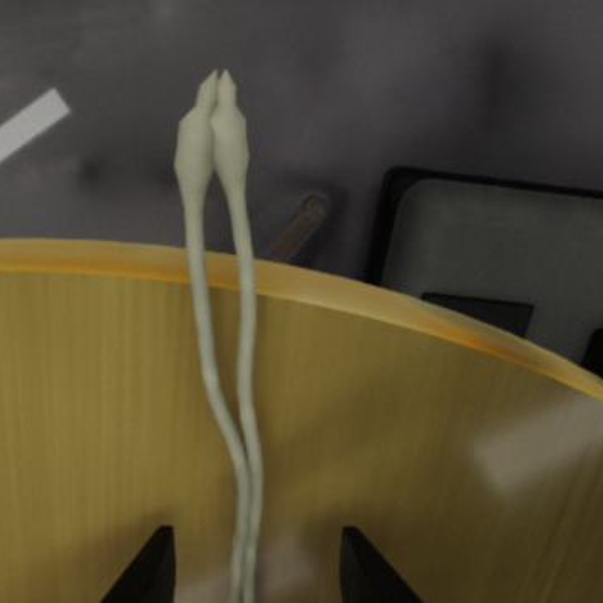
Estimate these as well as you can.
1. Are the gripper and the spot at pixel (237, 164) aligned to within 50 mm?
no
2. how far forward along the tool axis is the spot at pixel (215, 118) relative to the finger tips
8 mm more.
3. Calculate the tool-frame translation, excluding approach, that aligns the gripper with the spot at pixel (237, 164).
It's 4 mm left and 82 mm up.
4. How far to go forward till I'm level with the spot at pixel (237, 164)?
The spot at pixel (237, 164) is 7 mm ahead.
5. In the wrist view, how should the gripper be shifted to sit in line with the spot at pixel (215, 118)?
It needs 8 mm left and 90 mm up.
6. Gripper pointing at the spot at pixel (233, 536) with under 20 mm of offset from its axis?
yes
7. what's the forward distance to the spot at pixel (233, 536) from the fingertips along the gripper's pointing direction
That'd be 10 mm.
